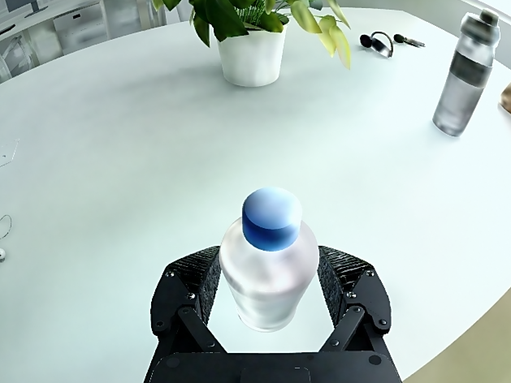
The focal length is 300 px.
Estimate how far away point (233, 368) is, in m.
0.09
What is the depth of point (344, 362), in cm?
8.6
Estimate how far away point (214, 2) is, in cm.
43.0
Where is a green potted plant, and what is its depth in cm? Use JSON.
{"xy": [255, 53], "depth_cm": 52.5}
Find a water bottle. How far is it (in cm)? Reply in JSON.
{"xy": [266, 284], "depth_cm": 16.7}
